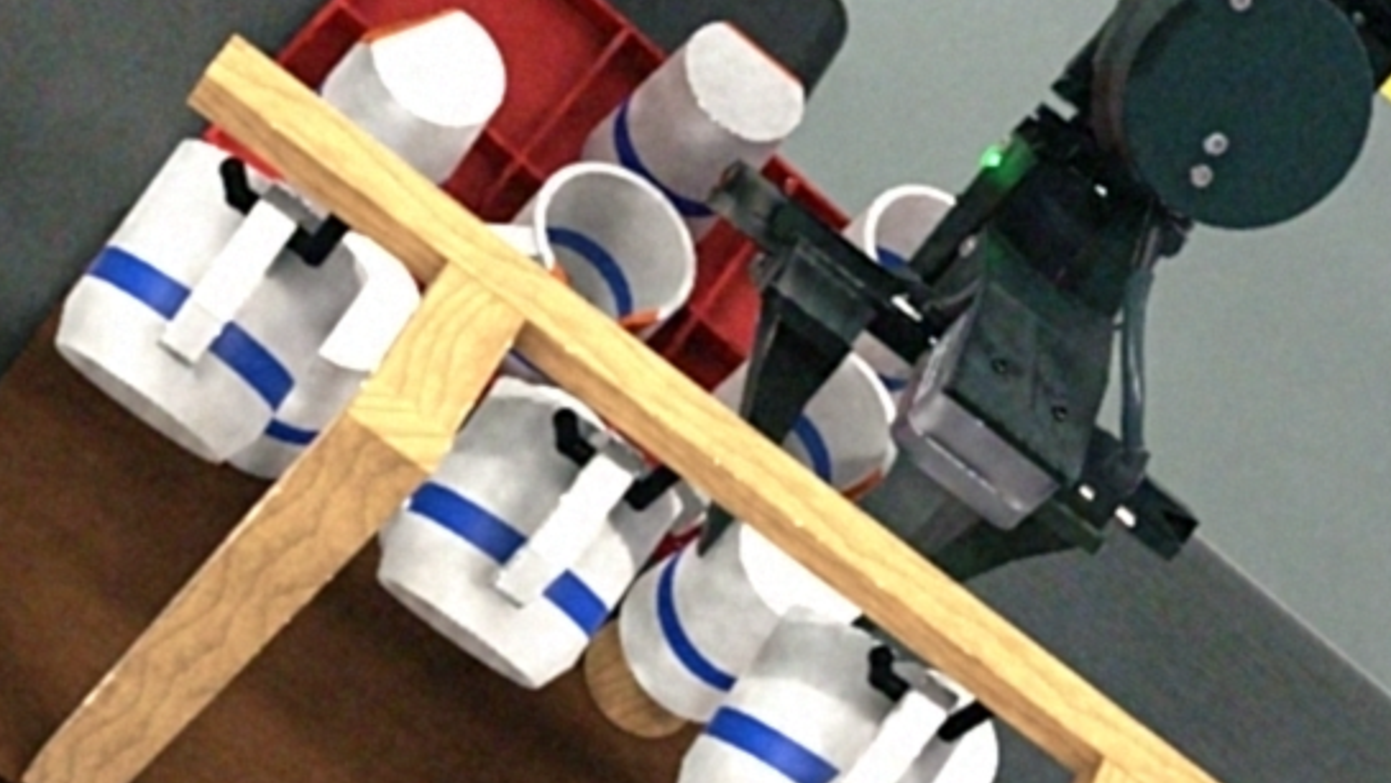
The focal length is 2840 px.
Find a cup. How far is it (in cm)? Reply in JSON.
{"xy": [164, 349], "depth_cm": 65.7}
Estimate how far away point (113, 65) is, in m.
0.893
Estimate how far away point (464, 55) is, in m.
0.867
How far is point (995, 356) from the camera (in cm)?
71.7
